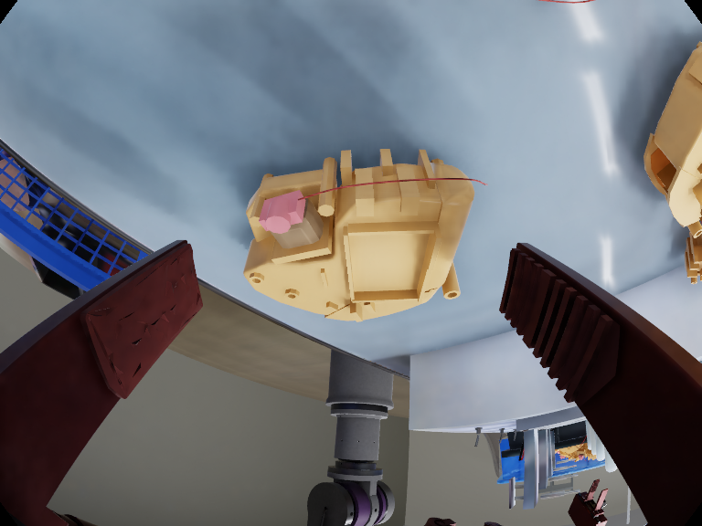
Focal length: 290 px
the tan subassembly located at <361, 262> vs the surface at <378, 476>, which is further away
The surface at <378, 476> is farther.
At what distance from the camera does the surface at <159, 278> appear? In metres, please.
Close to 0.060 metres.
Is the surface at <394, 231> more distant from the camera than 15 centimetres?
No.
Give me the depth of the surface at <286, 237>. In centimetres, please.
Somewhere near 8.9 centimetres.
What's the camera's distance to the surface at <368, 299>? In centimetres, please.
Its depth is about 11.2 centimetres.
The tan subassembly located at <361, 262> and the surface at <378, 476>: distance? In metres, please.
Straight line: 0.618 metres.
